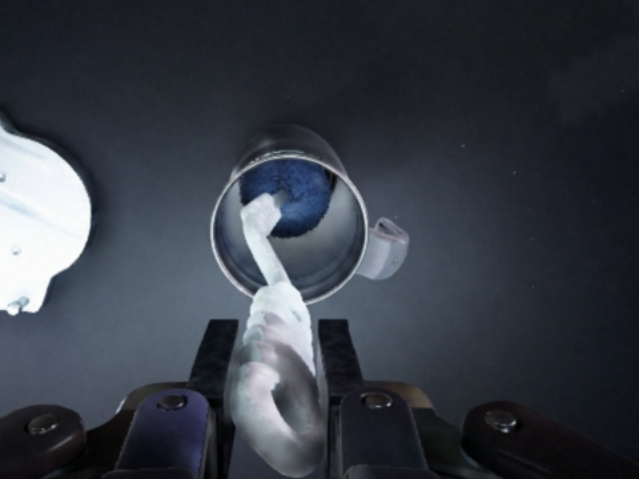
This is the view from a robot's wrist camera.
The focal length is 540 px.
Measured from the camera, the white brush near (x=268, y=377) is 10.8 centimeters away.
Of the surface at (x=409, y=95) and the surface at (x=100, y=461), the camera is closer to the surface at (x=100, y=461).
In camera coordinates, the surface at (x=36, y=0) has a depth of 45.5 centimeters.
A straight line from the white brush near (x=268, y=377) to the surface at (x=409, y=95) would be 43.1 centimeters long.
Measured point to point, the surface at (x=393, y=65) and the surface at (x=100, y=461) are 46.1 centimeters apart.
